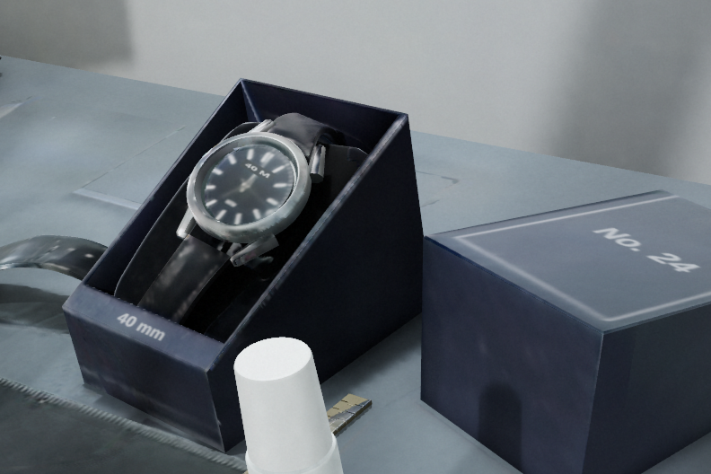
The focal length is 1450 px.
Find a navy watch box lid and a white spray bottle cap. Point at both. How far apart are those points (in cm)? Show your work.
Navy watch box lid: pixel (684, 290), depth ≈ 44.4 cm
White spray bottle cap: pixel (301, 423), depth ≈ 33.0 cm
Offset in the image plane ≈ 11.0 cm
Depth offset = 44.4 - 33.0 = 11.4 cm
Straight-line distance = √(offset in the image plane² + depth offset²) = √(11.0² + 11.4²) = 15.8 cm
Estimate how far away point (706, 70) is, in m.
0.587
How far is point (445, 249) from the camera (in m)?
0.461
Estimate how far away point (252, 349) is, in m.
0.333
